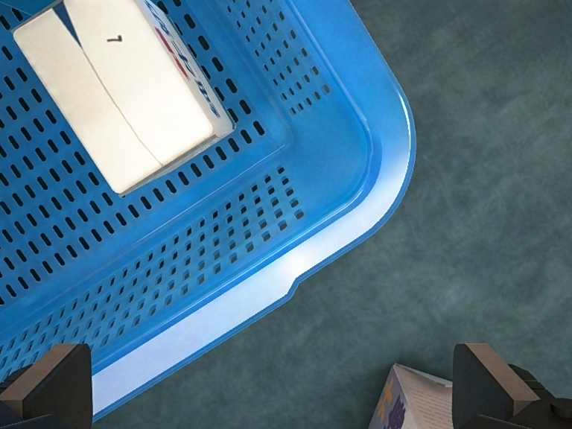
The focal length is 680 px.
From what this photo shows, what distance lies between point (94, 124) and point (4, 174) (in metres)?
0.13

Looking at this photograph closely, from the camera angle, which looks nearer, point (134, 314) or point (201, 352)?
point (201, 352)

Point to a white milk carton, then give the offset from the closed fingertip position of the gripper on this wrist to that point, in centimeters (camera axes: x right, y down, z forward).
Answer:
(129, 48), offset (-4.9, -9.4, 5.9)

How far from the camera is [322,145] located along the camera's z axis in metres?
0.29

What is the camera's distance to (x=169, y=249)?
316mm

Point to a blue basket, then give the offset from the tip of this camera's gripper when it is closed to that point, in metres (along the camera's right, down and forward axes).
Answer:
(319, 153), offset (0.018, -0.066, 0.126)

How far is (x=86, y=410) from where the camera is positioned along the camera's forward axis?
0.16 metres

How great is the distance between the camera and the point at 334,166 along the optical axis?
270 millimetres

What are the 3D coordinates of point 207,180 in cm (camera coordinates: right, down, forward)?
(-3.9, -1.7, 33.5)

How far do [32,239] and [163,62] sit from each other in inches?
6.17

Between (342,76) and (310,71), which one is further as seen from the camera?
(310,71)

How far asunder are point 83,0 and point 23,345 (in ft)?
0.57

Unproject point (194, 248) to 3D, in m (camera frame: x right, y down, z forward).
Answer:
(-0.040, 0.015, 0.298)

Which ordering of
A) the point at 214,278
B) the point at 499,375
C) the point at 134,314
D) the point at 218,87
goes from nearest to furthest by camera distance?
the point at 499,375, the point at 214,278, the point at 134,314, the point at 218,87

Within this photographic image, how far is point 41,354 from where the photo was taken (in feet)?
0.97

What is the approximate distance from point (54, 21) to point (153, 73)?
3.6 cm

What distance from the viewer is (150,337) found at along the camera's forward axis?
242 mm

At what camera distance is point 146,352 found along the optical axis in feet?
0.80

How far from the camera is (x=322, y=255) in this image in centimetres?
23.8
